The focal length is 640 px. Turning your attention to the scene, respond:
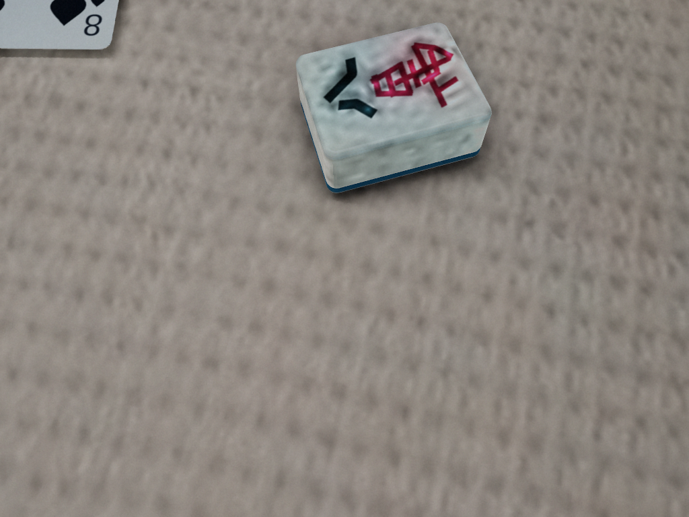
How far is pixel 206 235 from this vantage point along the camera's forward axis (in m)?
0.174

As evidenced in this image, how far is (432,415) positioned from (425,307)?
2.7cm

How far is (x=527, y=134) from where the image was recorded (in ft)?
0.607

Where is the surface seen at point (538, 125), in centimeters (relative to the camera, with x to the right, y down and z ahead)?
(5.6, -3.8, 18.6)

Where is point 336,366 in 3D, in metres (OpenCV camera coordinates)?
(-0.002, 0.027, 0.159)

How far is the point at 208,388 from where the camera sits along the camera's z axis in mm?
157

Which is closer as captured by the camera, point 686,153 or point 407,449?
point 407,449

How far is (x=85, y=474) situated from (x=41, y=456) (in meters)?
0.012

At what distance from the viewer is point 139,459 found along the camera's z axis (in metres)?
0.151

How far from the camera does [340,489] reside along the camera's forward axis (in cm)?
14.7

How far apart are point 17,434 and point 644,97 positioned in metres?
0.192

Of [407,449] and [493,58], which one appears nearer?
[407,449]

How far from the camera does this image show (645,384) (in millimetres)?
156

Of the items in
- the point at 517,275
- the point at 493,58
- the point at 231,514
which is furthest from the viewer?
the point at 493,58

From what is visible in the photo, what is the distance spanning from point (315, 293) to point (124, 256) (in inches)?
2.08

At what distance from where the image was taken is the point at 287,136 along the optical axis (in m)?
0.187

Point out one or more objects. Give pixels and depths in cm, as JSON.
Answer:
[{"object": "mahjong tile", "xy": [373, 106], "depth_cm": 16.3}]

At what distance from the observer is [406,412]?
154mm
